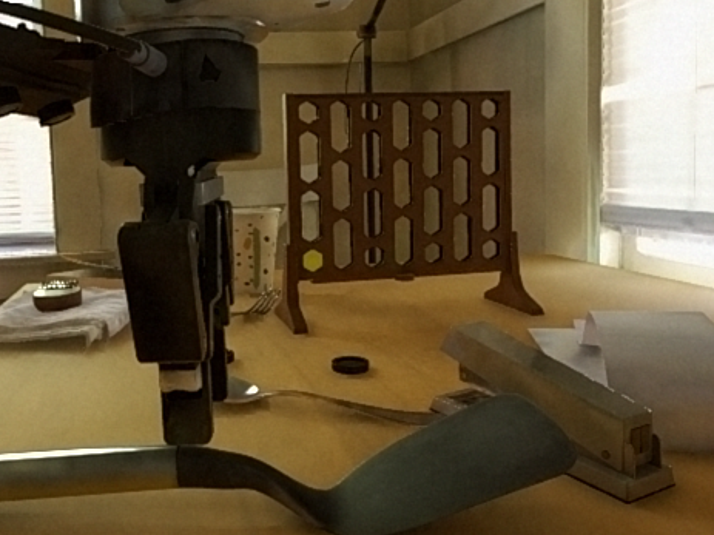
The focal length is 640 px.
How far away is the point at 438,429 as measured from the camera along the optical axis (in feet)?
1.158

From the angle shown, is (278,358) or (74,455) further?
(278,358)

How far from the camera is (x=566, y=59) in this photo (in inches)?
45.58

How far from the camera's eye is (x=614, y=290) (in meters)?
0.874

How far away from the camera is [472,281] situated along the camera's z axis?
942 millimetres

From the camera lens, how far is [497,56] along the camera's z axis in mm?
1398

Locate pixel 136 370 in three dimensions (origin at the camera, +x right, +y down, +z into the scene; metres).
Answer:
(-0.190, 0.087, 0.529)

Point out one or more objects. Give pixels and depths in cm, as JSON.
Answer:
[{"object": "brown game rack", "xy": [508, 238], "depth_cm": 76.0}, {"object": "white cloth", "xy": [101, 307], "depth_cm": 64.7}, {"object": "silver spoon", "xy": [417, 418], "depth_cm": 43.8}, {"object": "paper sheet", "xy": [702, 386], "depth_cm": 40.8}, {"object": "black spatula", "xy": [435, 466], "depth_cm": 31.6}]

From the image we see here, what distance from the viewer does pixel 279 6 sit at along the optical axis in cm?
23.5

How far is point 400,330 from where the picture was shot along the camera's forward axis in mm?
669

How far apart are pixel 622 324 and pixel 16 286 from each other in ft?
5.058

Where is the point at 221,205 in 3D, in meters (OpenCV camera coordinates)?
(-0.067, -0.031, 0.301)

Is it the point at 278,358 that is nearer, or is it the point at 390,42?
the point at 278,358

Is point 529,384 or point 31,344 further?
point 31,344

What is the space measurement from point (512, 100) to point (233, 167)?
0.751 meters

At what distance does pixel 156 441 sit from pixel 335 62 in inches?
59.76

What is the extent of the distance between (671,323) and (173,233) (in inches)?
14.48

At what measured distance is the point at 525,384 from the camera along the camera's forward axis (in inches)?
15.50
